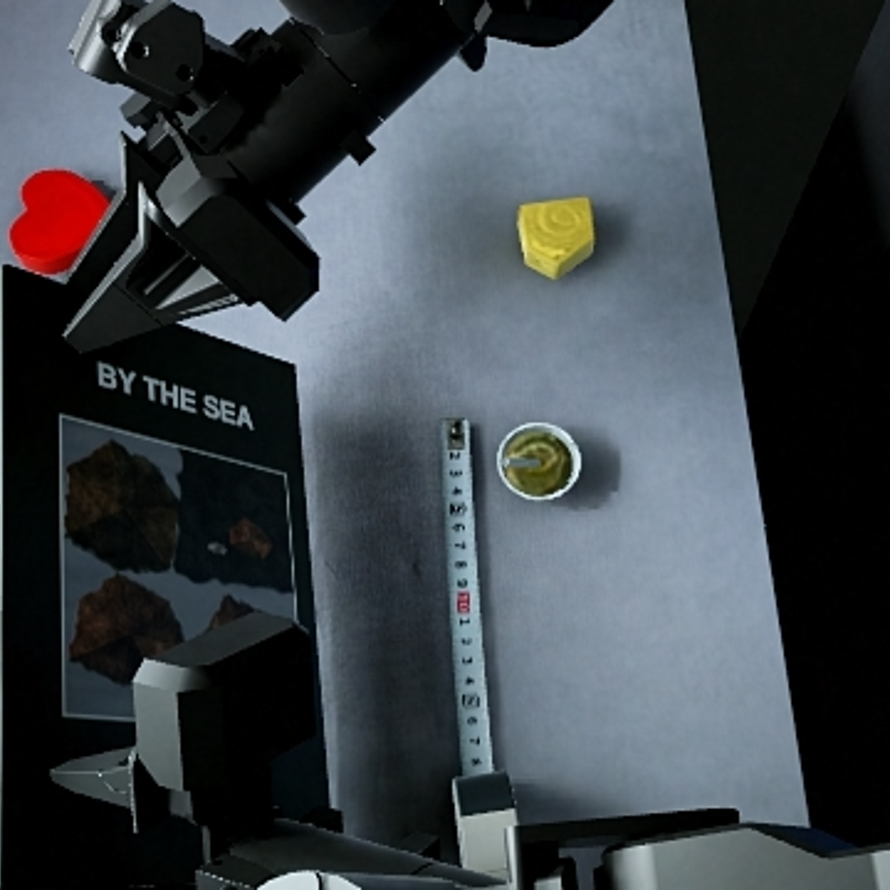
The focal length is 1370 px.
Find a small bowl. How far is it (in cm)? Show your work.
Position in the image: (525, 473)
Opposite edges: (538, 423), (538, 498)
Size in pixels = 498 - 423 = 75 px
Physical size ≈ 4.1 cm
Depth = focal length × physical size / size in pixels = 1370 × 4.1 / 75 = 74.9 cm
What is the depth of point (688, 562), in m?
0.721
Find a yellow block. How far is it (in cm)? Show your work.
Position in the image: (540, 231)
Opposite edges: (552, 200), (561, 274)
Size in pixels = √((561 - 552)² + (274 - 200)²) = 75 px
Physical size ≈ 4.4 cm
Depth = focal length × physical size / size in pixels = 1370 × 4.4 / 75 = 80.4 cm
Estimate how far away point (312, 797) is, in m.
0.599
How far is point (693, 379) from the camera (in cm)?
76.2
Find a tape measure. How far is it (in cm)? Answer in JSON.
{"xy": [478, 802], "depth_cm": 60.7}
